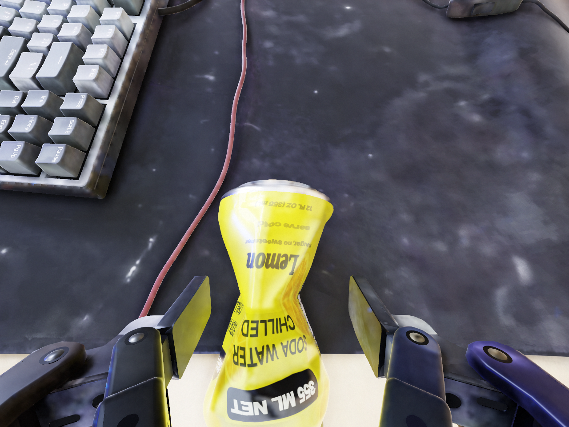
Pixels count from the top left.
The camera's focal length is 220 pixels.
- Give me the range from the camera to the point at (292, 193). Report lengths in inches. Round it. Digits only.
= 4
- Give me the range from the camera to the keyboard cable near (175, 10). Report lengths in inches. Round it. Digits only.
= 8
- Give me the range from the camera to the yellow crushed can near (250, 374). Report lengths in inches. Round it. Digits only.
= 3
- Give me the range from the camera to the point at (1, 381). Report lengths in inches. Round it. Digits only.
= 2
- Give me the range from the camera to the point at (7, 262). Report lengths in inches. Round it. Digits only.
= 6
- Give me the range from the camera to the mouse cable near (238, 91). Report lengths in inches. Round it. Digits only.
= 7
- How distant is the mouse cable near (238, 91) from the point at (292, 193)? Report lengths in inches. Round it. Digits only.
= 5
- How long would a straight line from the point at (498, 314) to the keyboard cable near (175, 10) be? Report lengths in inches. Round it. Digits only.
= 15
